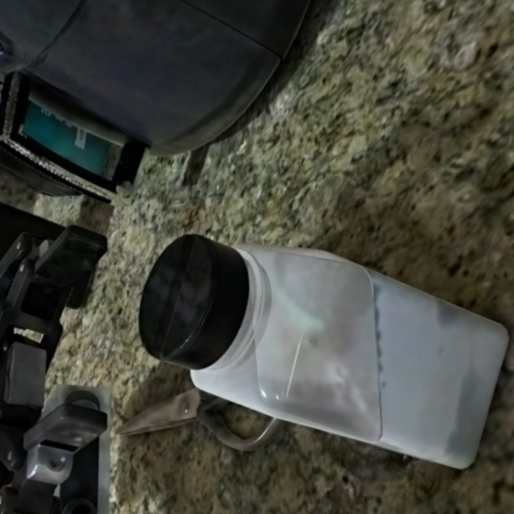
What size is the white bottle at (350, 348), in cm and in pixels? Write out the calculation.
Physical size ~ 17.5 cm
Edge pixels: (143, 288), (493, 390)
Apparent size = sqrt((493 - 143)**2 + (390 - 288)**2) = 365 px
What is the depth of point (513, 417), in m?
0.413
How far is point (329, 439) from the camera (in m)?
0.512
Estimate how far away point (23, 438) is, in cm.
39.2
